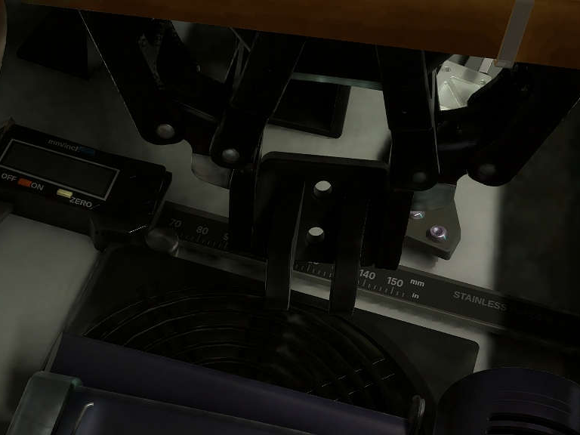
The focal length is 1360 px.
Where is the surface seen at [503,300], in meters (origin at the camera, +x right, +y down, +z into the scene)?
(0.073, 0.028, 0.466)

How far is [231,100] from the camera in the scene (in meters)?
0.358

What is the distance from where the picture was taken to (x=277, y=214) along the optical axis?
0.396 m

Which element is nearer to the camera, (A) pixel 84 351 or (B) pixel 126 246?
(A) pixel 84 351

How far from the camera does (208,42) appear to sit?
55.2cm

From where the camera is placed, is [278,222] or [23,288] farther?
[23,288]

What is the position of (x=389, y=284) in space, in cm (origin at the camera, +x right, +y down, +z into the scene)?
(3.4, 2.3, 46.6)

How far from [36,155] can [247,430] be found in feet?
0.516

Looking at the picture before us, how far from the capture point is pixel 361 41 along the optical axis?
236 millimetres

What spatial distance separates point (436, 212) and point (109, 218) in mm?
114

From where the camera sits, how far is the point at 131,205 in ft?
1.539

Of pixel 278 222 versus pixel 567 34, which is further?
pixel 278 222

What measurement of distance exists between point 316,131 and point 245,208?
0.129 metres

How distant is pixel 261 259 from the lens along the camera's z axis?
18.45 inches

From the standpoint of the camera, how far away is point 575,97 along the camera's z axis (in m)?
0.348

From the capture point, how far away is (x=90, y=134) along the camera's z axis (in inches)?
20.08

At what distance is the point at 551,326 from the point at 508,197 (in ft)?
0.219
